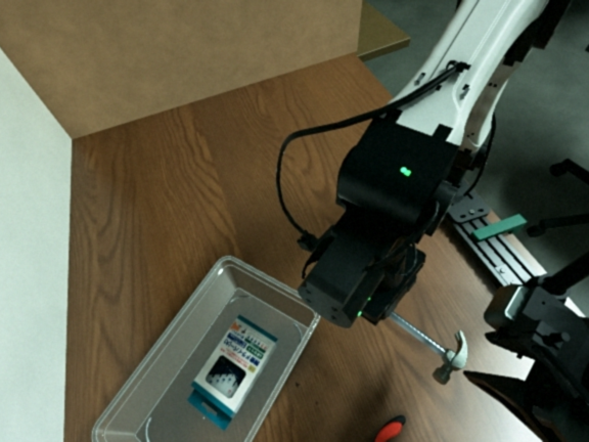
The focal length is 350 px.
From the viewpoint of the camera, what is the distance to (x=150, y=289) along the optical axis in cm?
64.4

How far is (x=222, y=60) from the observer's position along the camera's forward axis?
0.891 metres

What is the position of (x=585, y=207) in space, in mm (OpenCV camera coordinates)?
(1180, -56, 1573)

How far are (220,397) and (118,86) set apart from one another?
0.763 m

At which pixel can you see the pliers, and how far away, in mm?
(395, 429), 500 mm

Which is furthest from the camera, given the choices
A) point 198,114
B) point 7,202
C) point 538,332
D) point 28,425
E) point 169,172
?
point 198,114

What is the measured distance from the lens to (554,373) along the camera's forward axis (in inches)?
11.54

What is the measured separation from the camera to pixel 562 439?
299mm

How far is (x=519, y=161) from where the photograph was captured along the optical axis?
1.725 metres

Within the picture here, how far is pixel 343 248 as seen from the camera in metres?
0.301

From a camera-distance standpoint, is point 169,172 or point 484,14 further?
point 169,172

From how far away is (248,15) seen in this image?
2.723 ft

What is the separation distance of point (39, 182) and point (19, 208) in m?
0.112

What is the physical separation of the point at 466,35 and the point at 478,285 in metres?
0.457

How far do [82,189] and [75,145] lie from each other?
6.86 inches

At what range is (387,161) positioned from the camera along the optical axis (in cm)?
27.3

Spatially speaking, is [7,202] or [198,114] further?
[198,114]

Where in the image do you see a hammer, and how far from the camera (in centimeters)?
(447, 354), 45.0 centimeters

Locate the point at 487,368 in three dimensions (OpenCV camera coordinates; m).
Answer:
(0.283, 0.221, 0.555)
